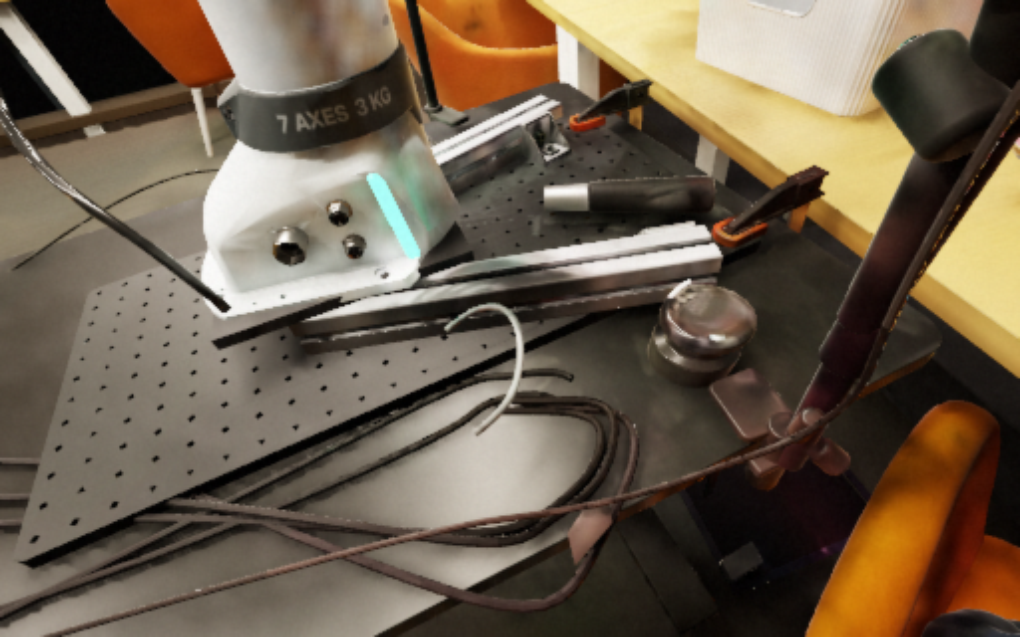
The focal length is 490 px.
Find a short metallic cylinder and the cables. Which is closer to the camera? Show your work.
Short metallic cylinder: at (684, 355), depth ~ 33.0 cm
Cables: at (369, 530), depth ~ 29.5 cm
Depths: 29.5 < 33.0
Closer to the camera: cables
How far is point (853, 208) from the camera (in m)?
0.46
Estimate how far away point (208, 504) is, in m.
0.32
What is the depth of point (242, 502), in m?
0.33
